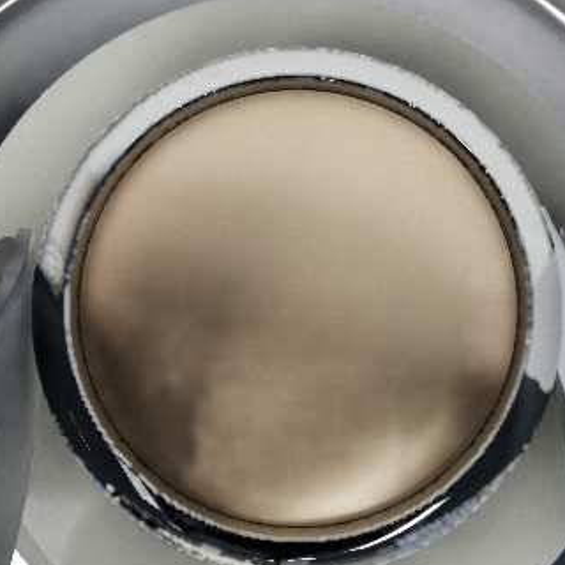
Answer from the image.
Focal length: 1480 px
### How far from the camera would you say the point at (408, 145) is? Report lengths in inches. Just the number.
4.8

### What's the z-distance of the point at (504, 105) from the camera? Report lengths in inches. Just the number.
5.9

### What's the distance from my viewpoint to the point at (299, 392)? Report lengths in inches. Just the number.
4.7

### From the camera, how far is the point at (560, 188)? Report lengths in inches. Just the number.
5.9

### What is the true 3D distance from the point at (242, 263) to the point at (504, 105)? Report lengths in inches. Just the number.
1.7

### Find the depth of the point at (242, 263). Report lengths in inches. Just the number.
4.7

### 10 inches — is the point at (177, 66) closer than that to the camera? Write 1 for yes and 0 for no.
1

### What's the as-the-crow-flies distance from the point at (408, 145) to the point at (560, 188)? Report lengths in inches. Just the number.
1.3

